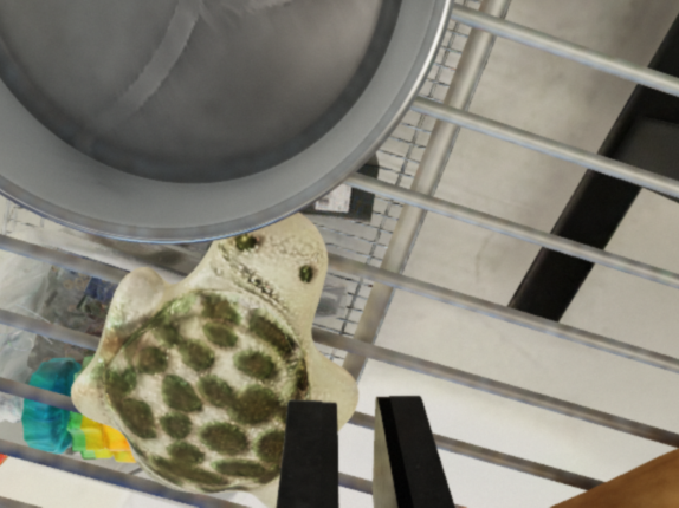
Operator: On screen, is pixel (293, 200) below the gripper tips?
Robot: No
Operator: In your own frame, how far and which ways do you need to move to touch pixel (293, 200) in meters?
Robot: Left by 0.010 meters, up by 0.038 meters and forward by 0.016 meters
